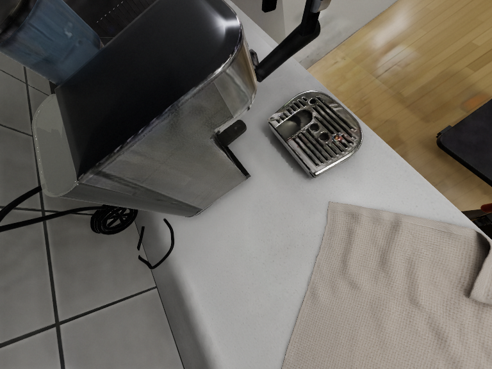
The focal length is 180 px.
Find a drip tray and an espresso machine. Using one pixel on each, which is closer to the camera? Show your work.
Drip tray: pixel (294, 122), depth ≈ 42.8 cm
Espresso machine: pixel (166, 159), depth ≈ 24.3 cm
Depths: 24.3 < 42.8
Answer: espresso machine
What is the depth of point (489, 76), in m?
1.085
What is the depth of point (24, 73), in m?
0.508
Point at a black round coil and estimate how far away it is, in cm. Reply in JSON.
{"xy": [101, 223], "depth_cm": 37.7}
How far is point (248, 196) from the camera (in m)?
0.450
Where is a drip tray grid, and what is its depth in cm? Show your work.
Pixel: (354, 130)
Opposite edges: (294, 149), (341, 108)
Span in pixels = sqrt((341 - 294)^2 + (149 - 108)^2) = 62 px
True span ≈ 12.9 cm
Depth = focal length * true span / span in pixels = 180 * 12.9 / 62 = 37.5 cm
